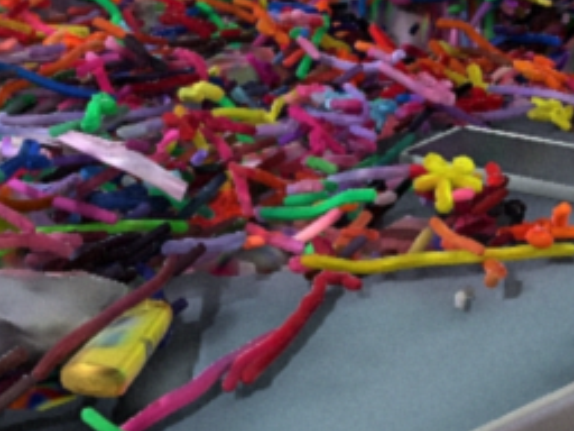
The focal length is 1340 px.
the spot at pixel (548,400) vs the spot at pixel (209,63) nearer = The spot at pixel (548,400)
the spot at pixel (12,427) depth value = 57.0 centimeters
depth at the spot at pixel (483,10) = 105.2 centimeters
